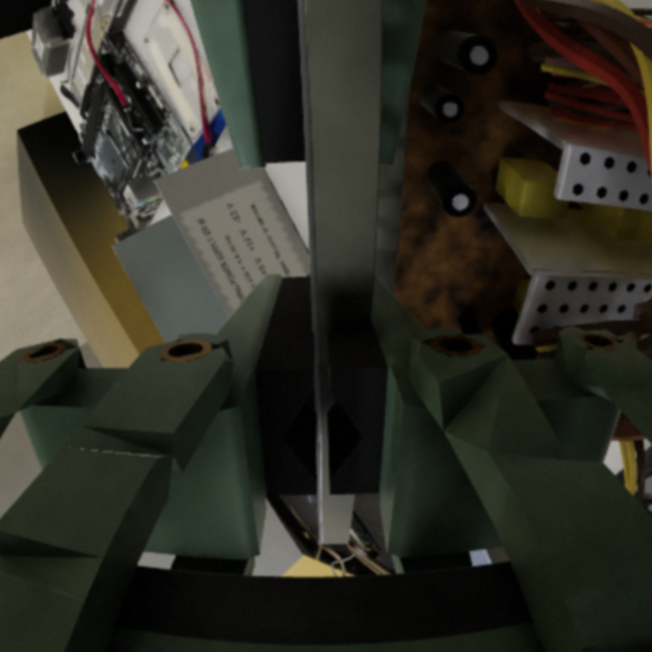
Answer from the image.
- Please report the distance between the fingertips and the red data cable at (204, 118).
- 0.252 m
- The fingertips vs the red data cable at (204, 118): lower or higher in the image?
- lower
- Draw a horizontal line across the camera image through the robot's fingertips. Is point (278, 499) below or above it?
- below
